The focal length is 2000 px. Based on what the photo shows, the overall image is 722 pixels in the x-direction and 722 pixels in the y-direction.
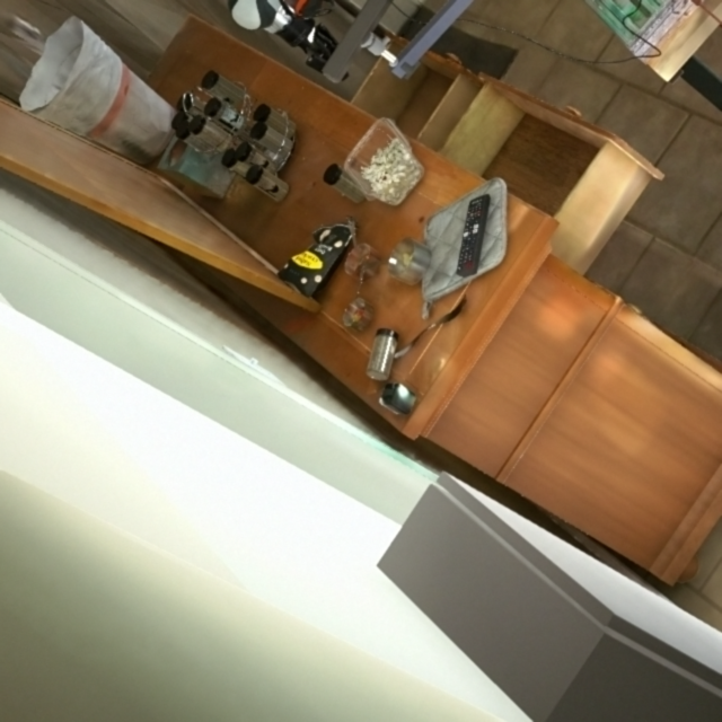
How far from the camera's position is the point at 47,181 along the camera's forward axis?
145.07 inches

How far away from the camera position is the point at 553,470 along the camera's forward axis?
3.906 meters

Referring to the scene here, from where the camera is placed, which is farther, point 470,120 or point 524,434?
point 470,120

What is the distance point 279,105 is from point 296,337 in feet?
2.397

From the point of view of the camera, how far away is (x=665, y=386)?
3.954 metres

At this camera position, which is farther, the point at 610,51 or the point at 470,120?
the point at 610,51

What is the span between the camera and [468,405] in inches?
148.07

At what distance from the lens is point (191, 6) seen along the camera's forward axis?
5702mm

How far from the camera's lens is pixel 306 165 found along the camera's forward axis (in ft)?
14.254

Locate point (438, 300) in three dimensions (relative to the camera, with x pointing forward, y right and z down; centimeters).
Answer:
(375.7, 14.5, -11.4)

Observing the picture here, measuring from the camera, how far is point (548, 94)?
5351mm

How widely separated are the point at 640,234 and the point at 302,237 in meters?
0.991

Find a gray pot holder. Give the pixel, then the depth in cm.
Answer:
[438,229], 383.9 cm

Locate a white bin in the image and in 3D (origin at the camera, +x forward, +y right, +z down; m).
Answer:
[90,93], at (4.715, -0.638, -0.632)

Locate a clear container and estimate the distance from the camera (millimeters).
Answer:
(388, 193), 3969 millimeters

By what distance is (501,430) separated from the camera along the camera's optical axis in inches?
150.20

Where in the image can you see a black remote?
(476, 227)

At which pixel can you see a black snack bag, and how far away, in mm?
[317,260], 4058 mm

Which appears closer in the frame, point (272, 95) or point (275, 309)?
point (275, 309)

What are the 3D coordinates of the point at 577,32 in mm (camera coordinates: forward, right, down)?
(5385, 582, -887)

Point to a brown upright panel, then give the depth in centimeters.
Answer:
(31, 143), 405.9 centimeters

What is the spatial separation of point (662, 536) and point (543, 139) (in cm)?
86.3

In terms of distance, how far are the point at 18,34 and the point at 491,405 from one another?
227.1 centimetres
